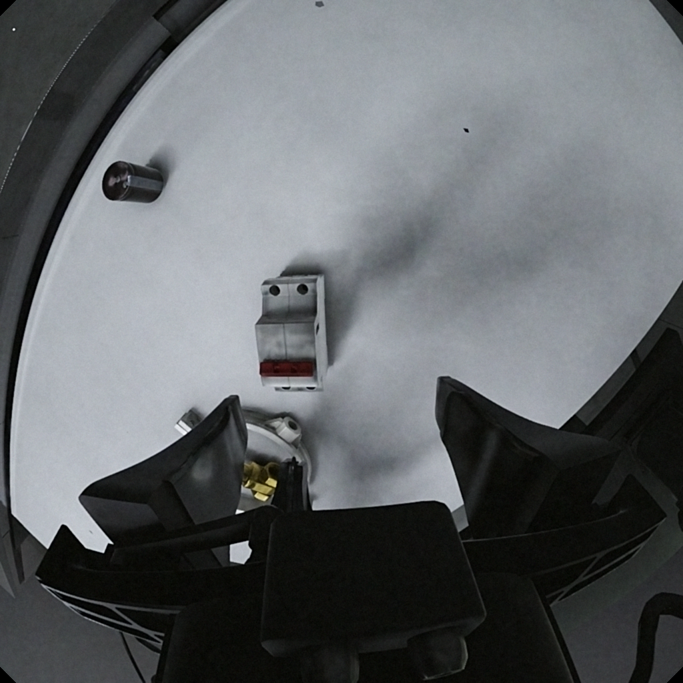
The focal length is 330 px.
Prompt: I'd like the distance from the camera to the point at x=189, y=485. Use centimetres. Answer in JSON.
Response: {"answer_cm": 6.9}

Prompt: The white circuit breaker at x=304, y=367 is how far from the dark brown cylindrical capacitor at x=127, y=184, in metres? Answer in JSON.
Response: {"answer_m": 0.175}

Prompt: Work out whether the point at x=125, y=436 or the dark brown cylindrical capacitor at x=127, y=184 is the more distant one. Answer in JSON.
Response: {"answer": "point at x=125, y=436"}

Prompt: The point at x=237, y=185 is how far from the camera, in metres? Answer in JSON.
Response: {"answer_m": 0.212}

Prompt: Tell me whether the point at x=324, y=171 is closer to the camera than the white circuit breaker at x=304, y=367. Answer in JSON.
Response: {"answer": false}

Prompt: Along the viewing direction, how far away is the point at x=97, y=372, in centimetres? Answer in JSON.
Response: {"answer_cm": 26.8}

